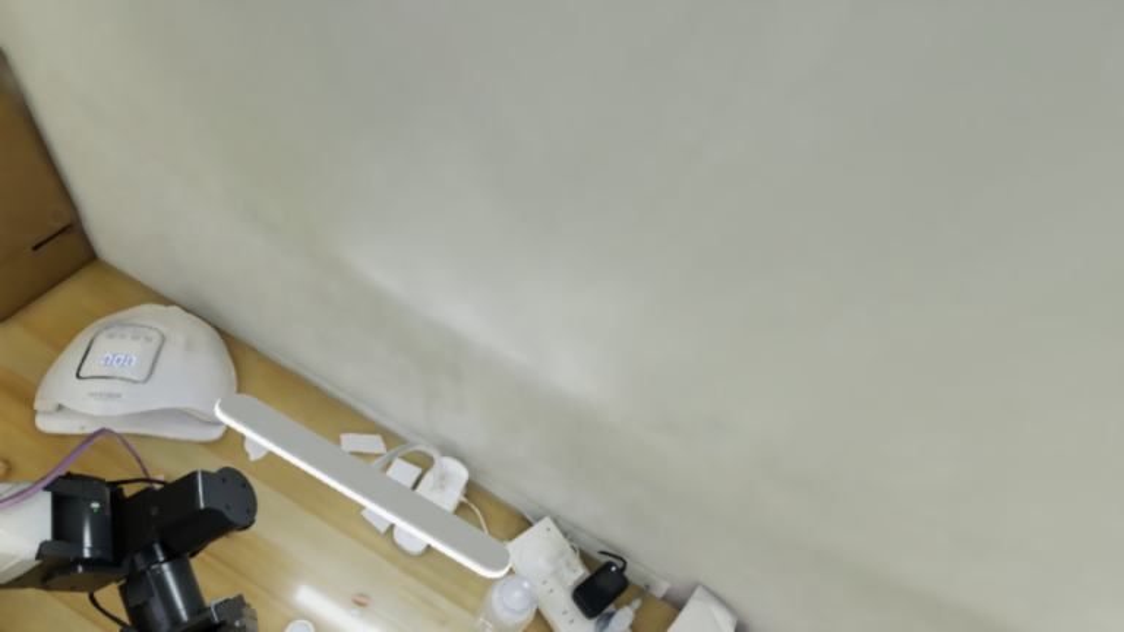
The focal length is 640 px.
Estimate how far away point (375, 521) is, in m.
0.806
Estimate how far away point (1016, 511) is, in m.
0.462
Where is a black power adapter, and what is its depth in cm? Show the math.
Location: (613, 581)
Endpoints: (578, 608), (626, 567)
Size in the image = √((626 − 578)² + (608 − 567)²) = 63 px
Physical size ≈ 7.9 cm
Depth = focal length × physical size / size in the image = 640 × 7.9 / 63 = 80.3 cm
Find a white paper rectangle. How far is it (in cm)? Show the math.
Location: (354, 441)
Endpoints: (341, 442), (383, 444)
Size in the image = √((383 − 341)² + (444 − 442)²) = 42 px
Physical size ≈ 5.5 cm
Depth = focal length × physical size / size in the image = 640 × 5.5 / 42 = 83.8 cm
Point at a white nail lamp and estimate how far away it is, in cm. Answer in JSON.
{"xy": [84, 389], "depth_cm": 73.7}
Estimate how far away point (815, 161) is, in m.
0.351
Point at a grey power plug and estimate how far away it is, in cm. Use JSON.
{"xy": [605, 622], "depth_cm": 76.1}
